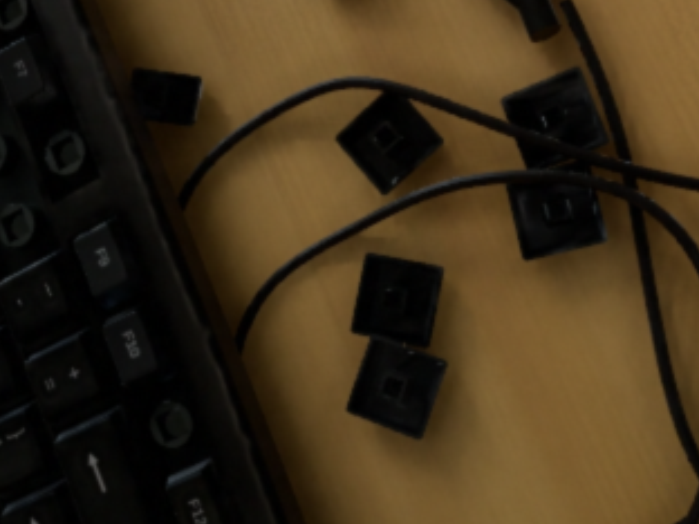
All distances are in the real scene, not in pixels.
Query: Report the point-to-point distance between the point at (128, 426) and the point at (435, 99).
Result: 97 millimeters
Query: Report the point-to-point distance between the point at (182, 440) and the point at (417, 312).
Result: 58 millimeters
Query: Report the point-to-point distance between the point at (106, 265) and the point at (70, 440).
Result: 39 millimeters
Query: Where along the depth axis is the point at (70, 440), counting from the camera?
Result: 233 millimeters
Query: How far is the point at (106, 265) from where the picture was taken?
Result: 232 millimeters
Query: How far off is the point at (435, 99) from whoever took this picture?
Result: 224 millimeters
